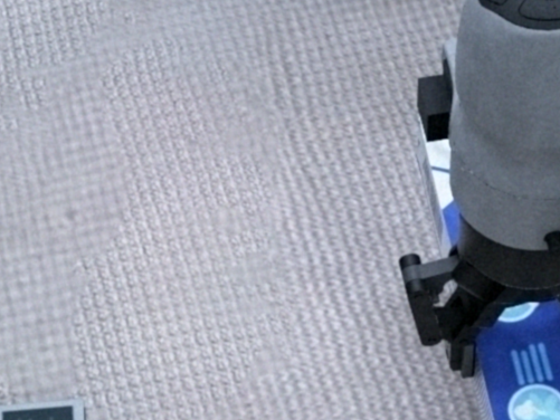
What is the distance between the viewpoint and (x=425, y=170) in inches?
69.40

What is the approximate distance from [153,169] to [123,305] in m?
0.121

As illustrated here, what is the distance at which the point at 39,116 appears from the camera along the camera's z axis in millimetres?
1981

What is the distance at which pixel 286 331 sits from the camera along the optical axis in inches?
72.35

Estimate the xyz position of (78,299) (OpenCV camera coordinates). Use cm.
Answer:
(-12.4, 5.5, 186.1)

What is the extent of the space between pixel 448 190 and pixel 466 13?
29.9 centimetres

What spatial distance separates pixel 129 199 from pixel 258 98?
124mm

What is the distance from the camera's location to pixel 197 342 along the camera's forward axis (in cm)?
183.3

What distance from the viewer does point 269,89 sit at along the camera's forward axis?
1994mm

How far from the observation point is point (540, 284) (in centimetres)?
158.0

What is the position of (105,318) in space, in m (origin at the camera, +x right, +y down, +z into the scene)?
(-0.107, 0.067, 1.849)

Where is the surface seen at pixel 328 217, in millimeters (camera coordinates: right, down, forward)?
(30, 5, 1906)

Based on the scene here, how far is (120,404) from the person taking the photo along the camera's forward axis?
179.9 centimetres

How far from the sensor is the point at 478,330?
5.431 feet

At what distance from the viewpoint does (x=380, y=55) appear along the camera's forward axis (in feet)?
6.609
